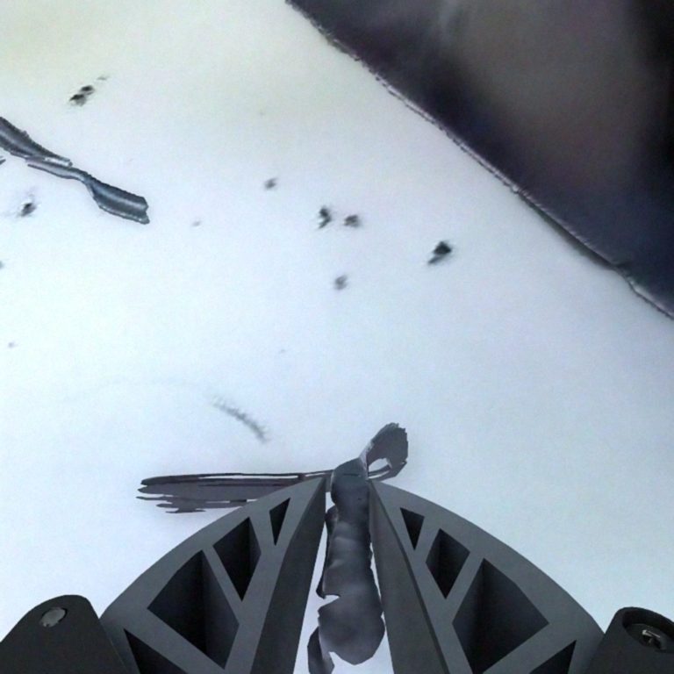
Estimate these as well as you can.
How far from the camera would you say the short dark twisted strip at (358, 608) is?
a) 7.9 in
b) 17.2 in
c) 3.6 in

c)

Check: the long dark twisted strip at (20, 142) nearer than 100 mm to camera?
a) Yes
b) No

b)

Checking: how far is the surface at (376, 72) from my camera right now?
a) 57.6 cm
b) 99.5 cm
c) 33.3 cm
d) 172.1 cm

c)

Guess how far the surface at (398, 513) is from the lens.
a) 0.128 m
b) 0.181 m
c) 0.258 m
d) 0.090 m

d)

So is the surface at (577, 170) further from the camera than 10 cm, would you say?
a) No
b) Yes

b)

